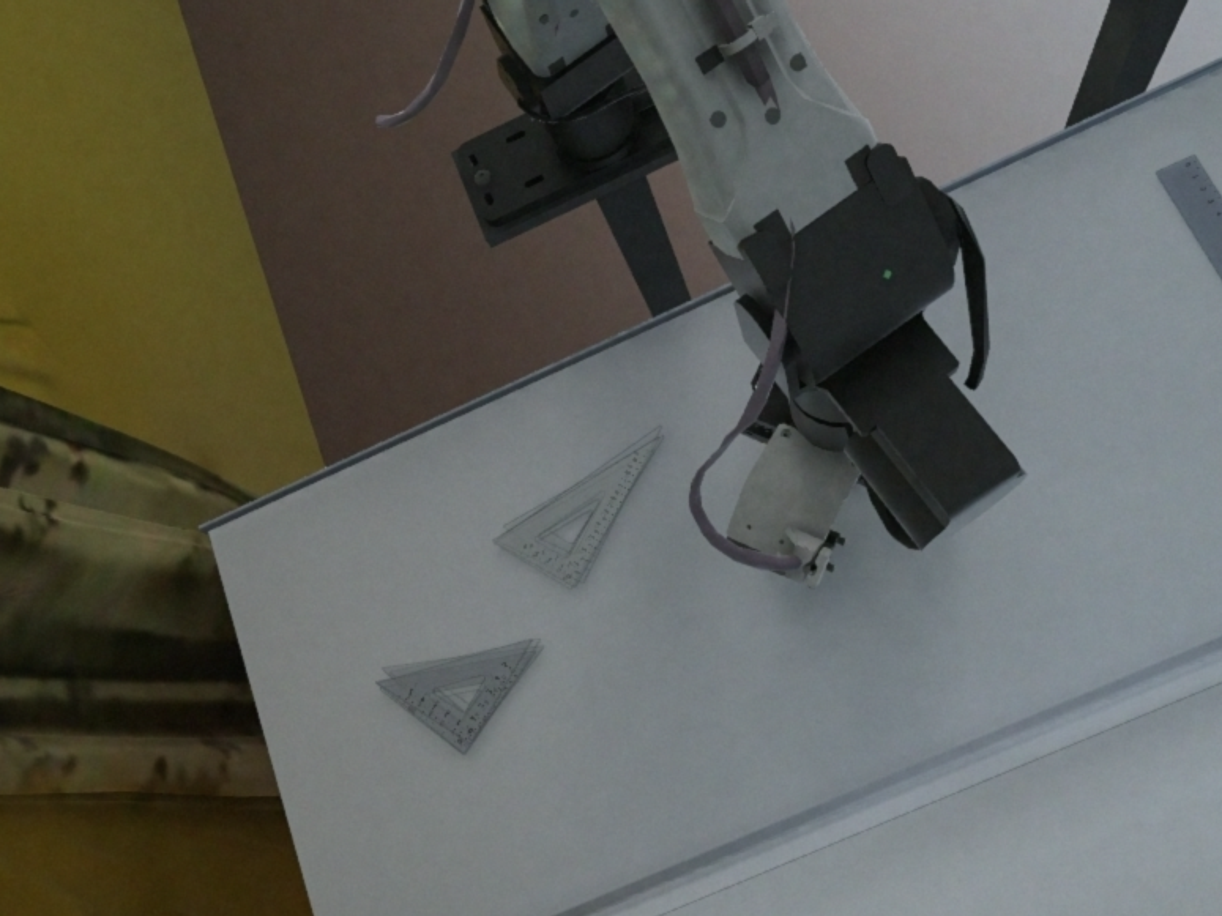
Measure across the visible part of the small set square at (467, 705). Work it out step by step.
Real size ≈ 5.2 cm
Opposite edges: (454, 660), (476, 736)
Apparent size = √((476 − 454)² + (736 − 660)²) = 79 px
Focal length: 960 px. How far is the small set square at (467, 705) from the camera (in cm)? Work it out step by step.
Distance = focal length × real size ÷ apparent size = 960 × 5.2 ÷ 79 = 63.2 cm
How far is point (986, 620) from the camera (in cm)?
59.6
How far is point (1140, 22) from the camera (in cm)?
79.7
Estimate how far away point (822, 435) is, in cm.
49.7
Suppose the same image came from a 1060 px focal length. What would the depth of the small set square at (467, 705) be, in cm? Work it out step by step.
Distance = focal length × real size ÷ apparent size = 1060 × 5.2 ÷ 79 = 69.8 cm
